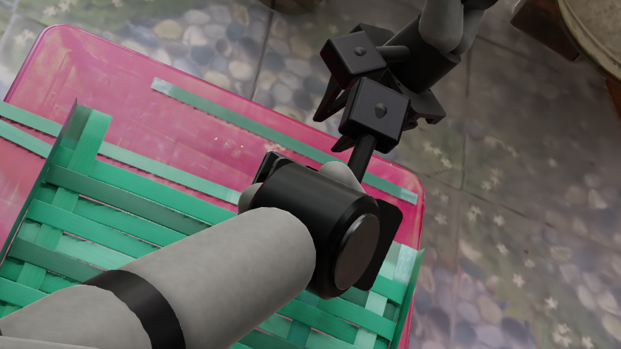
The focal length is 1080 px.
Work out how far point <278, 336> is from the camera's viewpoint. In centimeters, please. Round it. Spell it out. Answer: eighty-three centimetres
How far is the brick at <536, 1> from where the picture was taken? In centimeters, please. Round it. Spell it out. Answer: two hundred fourteen centimetres
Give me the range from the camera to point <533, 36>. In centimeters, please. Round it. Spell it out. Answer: two hundred nineteen centimetres
